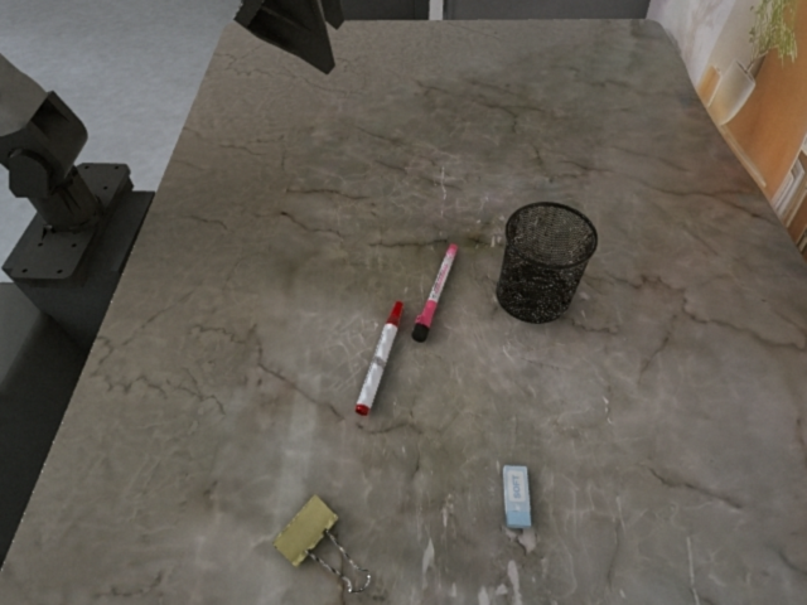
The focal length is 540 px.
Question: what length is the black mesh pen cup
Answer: Approx. 12.7 centimetres

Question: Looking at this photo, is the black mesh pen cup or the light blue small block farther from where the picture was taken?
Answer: The black mesh pen cup

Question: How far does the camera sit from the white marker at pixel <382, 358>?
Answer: Approx. 53.8 centimetres

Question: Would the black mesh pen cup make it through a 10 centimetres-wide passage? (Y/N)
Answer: Y

